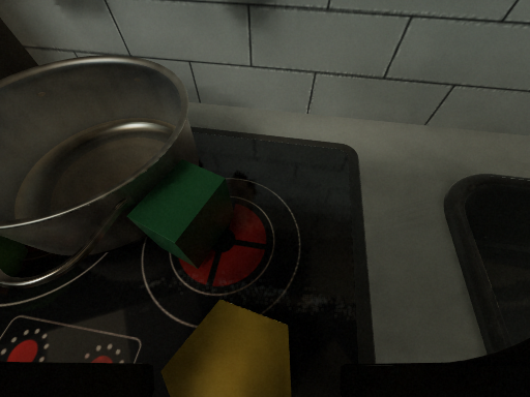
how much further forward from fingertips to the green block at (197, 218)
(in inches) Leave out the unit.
0.7
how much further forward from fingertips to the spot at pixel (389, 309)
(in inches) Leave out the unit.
1.1
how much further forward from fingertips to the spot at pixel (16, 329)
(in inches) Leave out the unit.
0.8
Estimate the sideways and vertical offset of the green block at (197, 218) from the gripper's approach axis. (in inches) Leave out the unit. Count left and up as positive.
[0.9, 2.3]
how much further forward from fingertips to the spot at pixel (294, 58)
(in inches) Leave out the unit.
3.6
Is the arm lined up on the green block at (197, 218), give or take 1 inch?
no
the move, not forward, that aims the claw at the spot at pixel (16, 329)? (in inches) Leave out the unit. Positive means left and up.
[4.4, 0.2]
